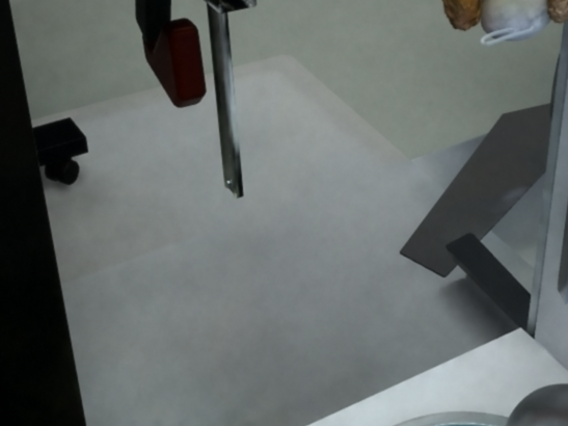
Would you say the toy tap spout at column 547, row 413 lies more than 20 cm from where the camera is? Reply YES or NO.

YES

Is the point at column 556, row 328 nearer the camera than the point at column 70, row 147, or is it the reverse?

point at column 556, row 328

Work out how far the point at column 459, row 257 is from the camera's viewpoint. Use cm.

135.4

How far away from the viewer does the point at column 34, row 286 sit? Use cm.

74.8

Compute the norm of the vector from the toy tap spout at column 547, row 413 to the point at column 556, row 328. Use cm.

23.8

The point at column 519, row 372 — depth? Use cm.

67.8

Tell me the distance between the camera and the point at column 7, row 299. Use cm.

74.3

